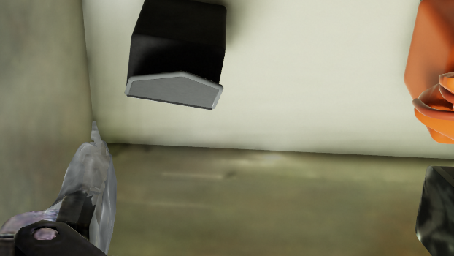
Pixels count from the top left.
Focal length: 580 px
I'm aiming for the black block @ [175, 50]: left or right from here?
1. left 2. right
1. left
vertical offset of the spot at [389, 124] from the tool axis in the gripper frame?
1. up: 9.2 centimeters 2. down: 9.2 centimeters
2. down: 9.2 centimeters
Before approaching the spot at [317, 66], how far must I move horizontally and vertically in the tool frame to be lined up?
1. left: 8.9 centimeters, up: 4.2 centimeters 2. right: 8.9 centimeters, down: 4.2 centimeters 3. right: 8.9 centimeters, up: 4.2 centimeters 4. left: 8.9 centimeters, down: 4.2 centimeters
2. right: 8.9 centimeters, down: 4.2 centimeters
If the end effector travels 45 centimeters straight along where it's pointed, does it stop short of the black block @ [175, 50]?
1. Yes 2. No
2. No
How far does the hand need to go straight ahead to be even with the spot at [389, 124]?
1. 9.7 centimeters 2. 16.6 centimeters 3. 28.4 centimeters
3. 28.4 centimeters
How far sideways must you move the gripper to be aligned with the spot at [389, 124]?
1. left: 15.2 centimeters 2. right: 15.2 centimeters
2. right: 15.2 centimeters
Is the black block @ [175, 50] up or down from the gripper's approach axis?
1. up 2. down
2. down
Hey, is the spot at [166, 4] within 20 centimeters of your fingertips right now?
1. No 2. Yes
1. No
